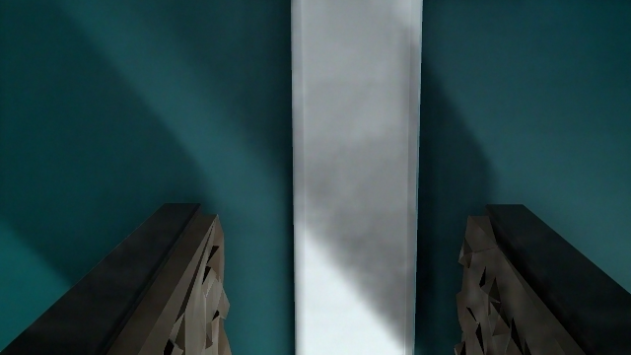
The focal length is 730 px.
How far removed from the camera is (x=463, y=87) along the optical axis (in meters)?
0.080

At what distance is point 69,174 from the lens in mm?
83

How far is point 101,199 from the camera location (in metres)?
0.084

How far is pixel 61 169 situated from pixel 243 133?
0.021 meters

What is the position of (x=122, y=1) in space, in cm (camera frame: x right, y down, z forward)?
(-2.1, -1.9, 7.8)

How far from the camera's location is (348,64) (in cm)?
7.5

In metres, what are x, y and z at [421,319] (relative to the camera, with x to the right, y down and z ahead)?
(0.013, 0.017, 0.086)

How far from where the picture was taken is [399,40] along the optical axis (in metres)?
0.075

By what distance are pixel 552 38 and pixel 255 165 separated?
35mm

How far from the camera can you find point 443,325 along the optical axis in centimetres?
8.6

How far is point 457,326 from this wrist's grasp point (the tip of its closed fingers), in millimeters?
16

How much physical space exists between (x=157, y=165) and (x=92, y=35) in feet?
0.052

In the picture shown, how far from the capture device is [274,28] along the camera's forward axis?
0.258 ft

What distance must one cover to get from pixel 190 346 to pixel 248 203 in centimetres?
2.5

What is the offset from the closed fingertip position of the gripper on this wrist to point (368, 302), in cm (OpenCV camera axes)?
(0.3, -0.2, 0.1)

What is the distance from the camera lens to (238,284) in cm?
8.5

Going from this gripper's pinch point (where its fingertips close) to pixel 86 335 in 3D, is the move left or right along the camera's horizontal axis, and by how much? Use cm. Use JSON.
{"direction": "left", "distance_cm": 1.7}

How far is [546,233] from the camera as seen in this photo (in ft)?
0.218

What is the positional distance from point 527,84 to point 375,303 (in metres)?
0.029

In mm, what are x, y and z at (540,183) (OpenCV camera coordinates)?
(25, 1, 82)

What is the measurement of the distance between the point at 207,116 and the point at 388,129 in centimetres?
2.0
